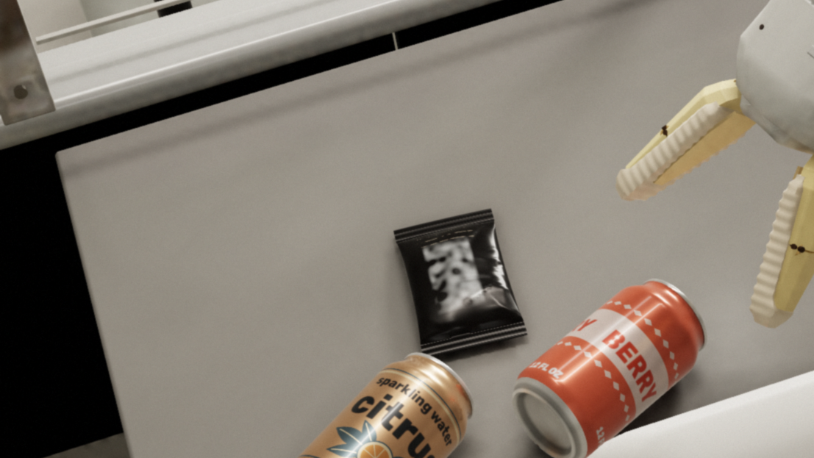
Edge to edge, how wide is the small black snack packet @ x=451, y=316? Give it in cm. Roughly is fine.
6

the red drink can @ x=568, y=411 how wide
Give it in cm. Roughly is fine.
6

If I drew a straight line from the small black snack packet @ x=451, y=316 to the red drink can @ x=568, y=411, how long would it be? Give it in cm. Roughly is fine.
15

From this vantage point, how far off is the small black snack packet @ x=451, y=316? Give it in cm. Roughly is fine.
137

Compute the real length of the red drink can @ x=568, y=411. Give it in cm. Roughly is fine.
13

